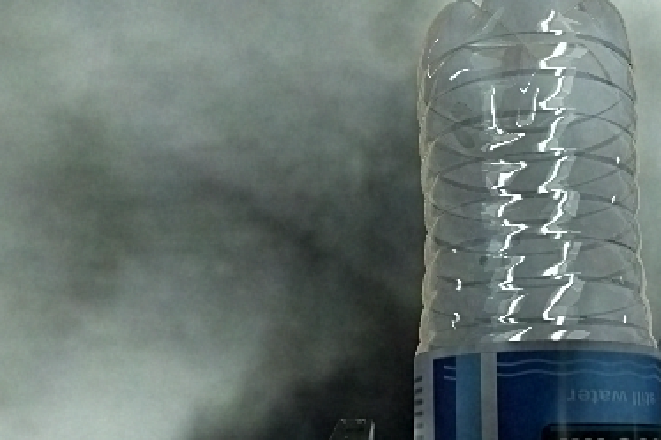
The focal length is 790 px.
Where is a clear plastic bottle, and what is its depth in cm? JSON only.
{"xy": [559, 115], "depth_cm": 19.3}
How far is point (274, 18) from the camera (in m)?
0.218
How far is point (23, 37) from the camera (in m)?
0.180
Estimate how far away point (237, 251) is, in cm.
20.1
